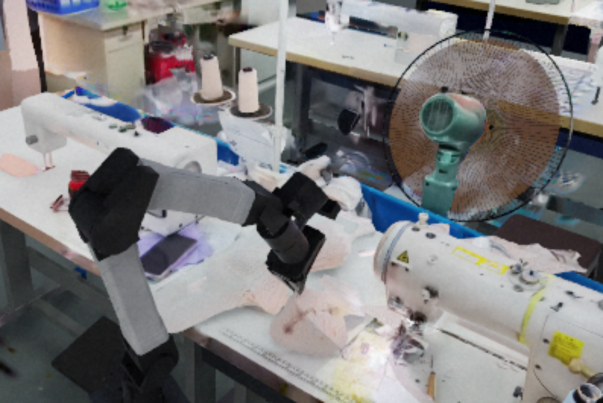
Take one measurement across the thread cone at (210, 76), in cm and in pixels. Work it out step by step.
True span ≈ 11.3 cm
Edge pixels: (206, 54), (214, 98)
Span in pixels = √((214 - 206)² + (98 - 54)²) = 45 px
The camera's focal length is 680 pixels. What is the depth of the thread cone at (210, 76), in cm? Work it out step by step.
Depth = focal length × true span / span in pixels = 680 × 11.3 / 45 = 170.8 cm
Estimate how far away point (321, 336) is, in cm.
122.0
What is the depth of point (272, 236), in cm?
107.4
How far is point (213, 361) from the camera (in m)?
1.340
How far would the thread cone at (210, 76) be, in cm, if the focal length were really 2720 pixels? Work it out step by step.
Depth = focal length × true span / span in pixels = 2720 × 11.3 / 45 = 683.0 cm
